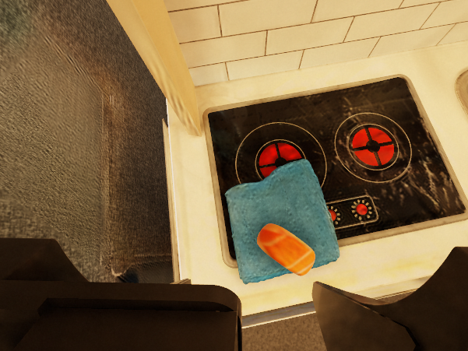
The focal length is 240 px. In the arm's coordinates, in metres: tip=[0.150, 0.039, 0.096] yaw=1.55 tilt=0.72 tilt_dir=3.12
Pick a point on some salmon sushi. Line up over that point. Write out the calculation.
Salmon sushi: pixel (273, 245)
Going straight down, the gripper lands at: (251, 269)
Gap right in the image ≈ 0.020 m
Gap up in the image ≈ 0.024 m
Image right, in the arm's axes = (cos(yaw), sin(yaw)) = (cos(1.55), sin(1.55)) = (0.021, 1.000)
Image up, in the arm's axes = (-sin(yaw), cos(yaw)) = (-1.000, 0.021)
Move = gap right * image right + gap up * image up = 0.020 * (0.021, 1.000) + 0.024 * (-1.000, 0.021) = (-0.024, 0.021) m
Goal = tip + move = (0.150, 0.039) + (-0.024, 0.021) = (0.126, 0.060) m
Length of the move = sqrt((-0.024)^2 + 0.021^2) = 0.032 m
Lined up to begin with (within 0.02 m)? 0.032 >= 0.02, so no
